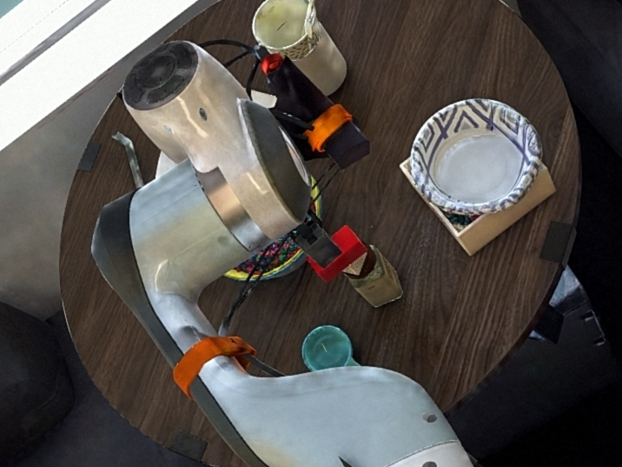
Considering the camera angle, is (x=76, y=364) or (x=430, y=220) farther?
(x=76, y=364)

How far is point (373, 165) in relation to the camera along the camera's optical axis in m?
1.303

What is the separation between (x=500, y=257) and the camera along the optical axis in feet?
3.874

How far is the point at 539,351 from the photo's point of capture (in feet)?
5.545

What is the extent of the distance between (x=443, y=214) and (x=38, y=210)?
1.163m

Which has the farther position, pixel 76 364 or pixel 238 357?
pixel 76 364

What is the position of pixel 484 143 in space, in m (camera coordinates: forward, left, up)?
(1.183, -0.212, 0.109)

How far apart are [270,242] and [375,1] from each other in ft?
2.417

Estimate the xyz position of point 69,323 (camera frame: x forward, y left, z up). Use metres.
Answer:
(1.399, 0.351, -0.130)

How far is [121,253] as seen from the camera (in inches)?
29.40

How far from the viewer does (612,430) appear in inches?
80.31

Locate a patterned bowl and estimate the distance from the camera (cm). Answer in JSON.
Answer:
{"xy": [479, 150], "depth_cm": 118.1}

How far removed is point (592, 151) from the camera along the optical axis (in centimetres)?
230.2

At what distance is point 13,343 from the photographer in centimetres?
205.3

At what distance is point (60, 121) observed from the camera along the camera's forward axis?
1900mm

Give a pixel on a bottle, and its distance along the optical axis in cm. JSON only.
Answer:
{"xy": [384, 292], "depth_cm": 118.6}

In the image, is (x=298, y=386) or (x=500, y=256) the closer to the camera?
(x=298, y=386)

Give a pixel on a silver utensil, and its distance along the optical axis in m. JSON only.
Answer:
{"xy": [129, 148], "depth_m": 1.479}

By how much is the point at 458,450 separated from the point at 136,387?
74.3cm

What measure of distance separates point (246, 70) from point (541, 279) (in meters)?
0.566
